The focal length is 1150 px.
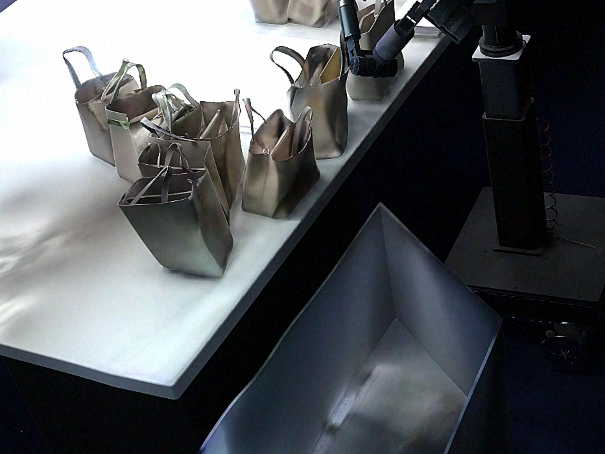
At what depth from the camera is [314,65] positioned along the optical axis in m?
3.873

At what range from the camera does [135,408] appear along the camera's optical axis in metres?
3.380

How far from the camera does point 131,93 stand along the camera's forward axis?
3.864 m

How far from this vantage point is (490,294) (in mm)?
3854

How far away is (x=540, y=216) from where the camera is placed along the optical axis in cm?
391.2

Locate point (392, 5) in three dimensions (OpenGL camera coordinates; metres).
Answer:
(0.315, 0.775, -4.015)

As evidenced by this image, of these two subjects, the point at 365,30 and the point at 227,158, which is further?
the point at 365,30

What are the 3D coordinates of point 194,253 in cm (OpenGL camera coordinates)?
(-31.2, -7.8, -334.6)

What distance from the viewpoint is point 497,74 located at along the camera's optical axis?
3556 millimetres

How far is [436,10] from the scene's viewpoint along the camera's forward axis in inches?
120.67

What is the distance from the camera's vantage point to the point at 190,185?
11.258ft

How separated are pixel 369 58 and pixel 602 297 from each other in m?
1.135

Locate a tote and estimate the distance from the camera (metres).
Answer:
[176,229], 3.313 metres

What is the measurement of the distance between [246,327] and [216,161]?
0.530 metres

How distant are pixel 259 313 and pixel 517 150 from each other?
0.988 m

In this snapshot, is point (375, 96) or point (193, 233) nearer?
point (193, 233)

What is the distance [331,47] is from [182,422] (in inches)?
53.29

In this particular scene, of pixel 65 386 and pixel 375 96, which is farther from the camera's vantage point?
pixel 375 96
